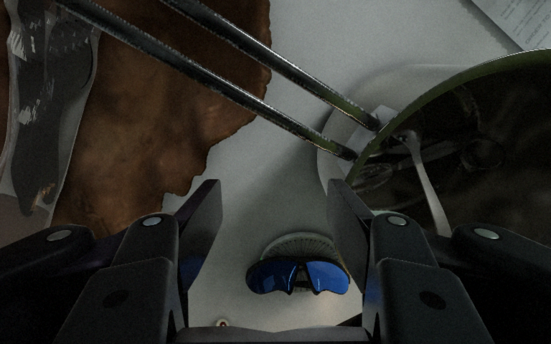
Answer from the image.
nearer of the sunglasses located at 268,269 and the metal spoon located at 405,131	The metal spoon
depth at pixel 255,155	227 millimetres
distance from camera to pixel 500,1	174 millimetres
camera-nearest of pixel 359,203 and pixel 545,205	Pixel 359,203
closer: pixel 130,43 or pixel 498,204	Pixel 130,43
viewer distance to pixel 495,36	187 millimetres
